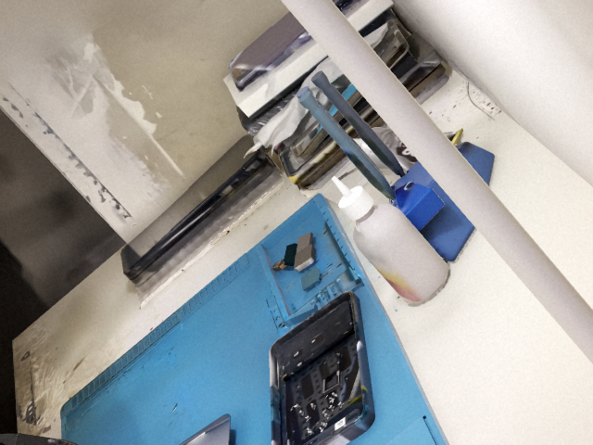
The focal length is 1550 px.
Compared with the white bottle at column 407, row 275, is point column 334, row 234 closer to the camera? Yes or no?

no

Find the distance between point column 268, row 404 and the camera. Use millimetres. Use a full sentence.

The range from the camera to point column 268, row 404 is 1075 mm.

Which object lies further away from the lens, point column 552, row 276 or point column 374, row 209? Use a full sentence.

Of the pair point column 552, row 276 and point column 374, row 209, the one farther out is point column 374, row 209.

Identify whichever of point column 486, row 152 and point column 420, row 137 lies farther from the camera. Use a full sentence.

As for point column 486, row 152 and point column 420, row 137, the farther away is point column 486, row 152.

